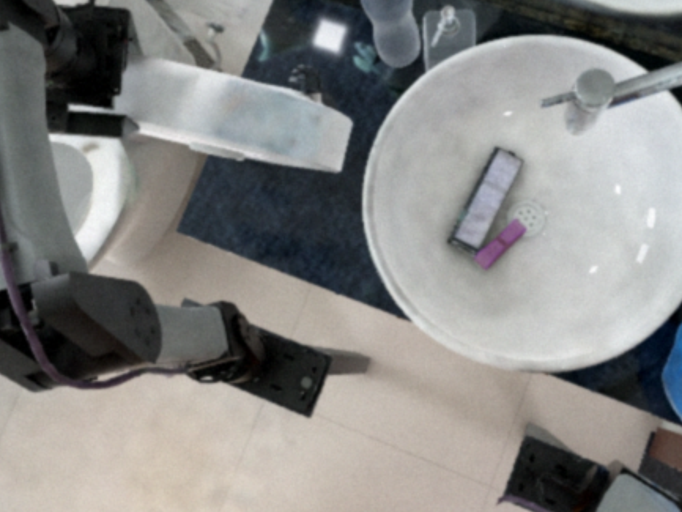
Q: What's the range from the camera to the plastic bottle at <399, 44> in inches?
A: I'd say 39.3in.
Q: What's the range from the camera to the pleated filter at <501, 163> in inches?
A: I'd say 38.7in.
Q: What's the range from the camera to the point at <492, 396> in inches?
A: I'd say 69.6in.
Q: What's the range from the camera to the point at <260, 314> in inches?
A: I'd say 75.0in.
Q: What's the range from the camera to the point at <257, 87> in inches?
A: I'd say 29.8in.
